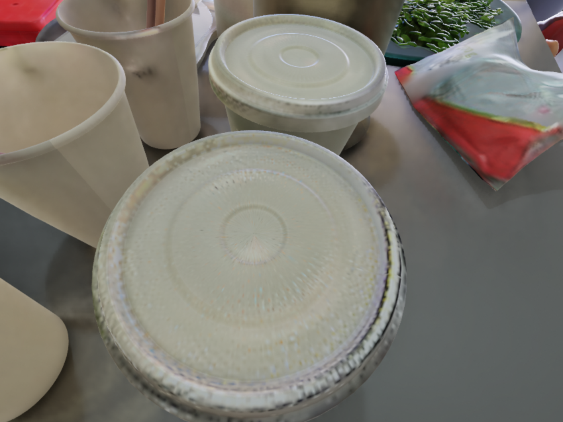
depth at the chopped green vegetables seen at x=447, y=23	0.326 m
the point at x=467, y=116 observed depth	0.237 m
proximity winner the point at x=122, y=145 vs the point at x=467, y=296	the point at x=122, y=145
farthest of the point at x=315, y=126 and the point at x=127, y=183	the point at x=127, y=183
the point at x=66, y=188 distance from viewpoint	0.106 m
